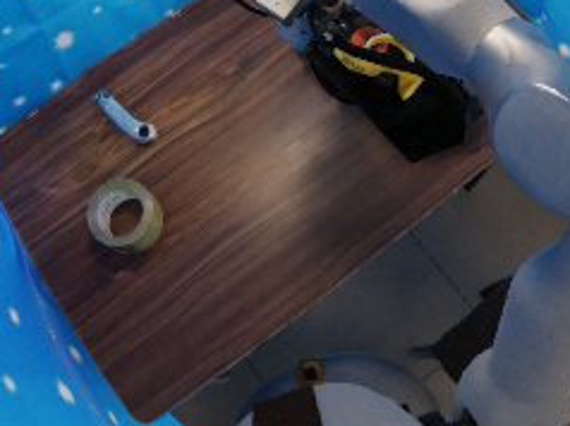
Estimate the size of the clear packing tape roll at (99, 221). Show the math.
Physical size ≈ 11.3 cm
Edge pixels: (99, 241), (148, 192)
Apparent size = √((148 - 99)² + (241 - 192)²) = 69 px
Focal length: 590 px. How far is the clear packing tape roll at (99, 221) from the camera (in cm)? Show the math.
Distance from the camera = focal length · physical size / apparent size = 590 · 11.3 / 69 = 96.6 cm
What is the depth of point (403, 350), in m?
1.630
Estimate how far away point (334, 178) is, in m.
1.006
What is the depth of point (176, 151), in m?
1.021
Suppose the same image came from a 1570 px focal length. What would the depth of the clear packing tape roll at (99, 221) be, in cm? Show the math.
Distance from the camera = focal length · physical size / apparent size = 1570 · 11.3 / 69 = 257.1 cm
